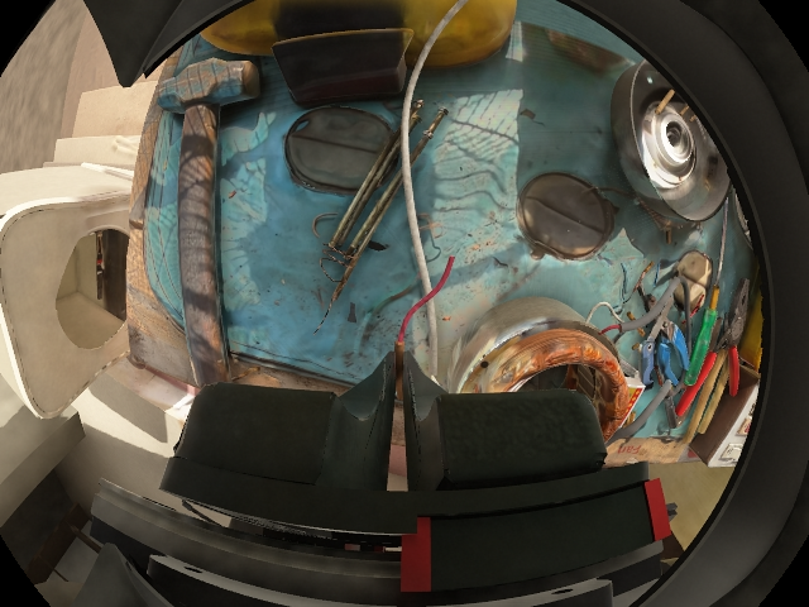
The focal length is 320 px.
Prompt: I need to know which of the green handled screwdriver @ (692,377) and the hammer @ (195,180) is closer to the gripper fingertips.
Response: the hammer

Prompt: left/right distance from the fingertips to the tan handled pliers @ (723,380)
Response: 37.8 cm right

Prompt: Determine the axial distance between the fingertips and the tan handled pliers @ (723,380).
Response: 1.9 cm

